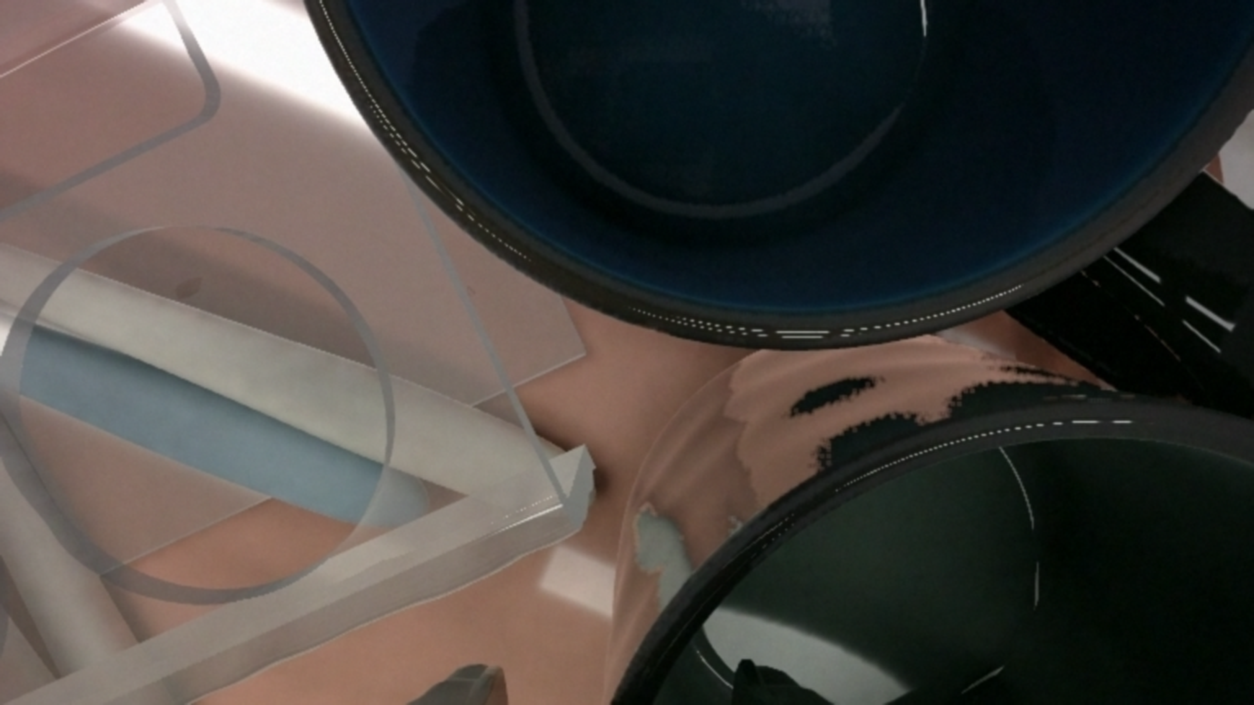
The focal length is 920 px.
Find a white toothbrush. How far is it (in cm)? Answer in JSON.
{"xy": [168, 345], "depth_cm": 14.8}
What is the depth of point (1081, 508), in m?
0.157
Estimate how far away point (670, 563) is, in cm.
9.5
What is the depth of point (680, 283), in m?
0.090
